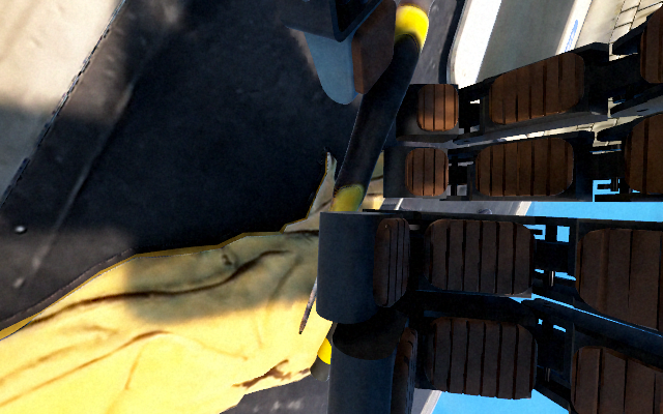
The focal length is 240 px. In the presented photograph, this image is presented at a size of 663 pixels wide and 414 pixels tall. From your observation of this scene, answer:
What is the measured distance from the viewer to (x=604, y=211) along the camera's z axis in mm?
353

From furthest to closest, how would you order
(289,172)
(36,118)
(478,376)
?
(289,172), (36,118), (478,376)

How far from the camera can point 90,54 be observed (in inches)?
3.19

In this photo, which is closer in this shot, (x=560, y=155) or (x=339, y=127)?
(x=560, y=155)

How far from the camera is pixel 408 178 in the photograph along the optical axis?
0.290 feet

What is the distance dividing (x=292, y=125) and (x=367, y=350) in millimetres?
112

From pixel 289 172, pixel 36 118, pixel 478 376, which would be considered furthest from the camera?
pixel 289 172

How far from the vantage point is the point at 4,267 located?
0.082 meters

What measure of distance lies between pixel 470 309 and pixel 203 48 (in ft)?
0.430

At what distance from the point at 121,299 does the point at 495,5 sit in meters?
0.281

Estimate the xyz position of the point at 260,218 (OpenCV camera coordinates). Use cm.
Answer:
(-3.8, 0.6, 13.0)

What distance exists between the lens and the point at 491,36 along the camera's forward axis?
7.34 inches

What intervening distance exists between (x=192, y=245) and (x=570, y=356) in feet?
0.447

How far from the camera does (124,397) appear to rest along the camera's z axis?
0.345 feet

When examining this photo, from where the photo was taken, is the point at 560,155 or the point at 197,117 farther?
the point at 197,117

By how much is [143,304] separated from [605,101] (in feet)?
0.565

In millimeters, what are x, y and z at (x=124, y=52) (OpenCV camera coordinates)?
(-73, -55, 86)

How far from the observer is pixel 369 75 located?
0.233ft

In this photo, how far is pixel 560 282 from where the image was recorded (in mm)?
62

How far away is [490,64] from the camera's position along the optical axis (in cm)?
19.5

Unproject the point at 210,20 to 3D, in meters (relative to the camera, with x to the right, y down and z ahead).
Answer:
(-0.049, -0.075, 0.097)

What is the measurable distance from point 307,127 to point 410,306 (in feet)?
0.338

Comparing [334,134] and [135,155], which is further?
[334,134]
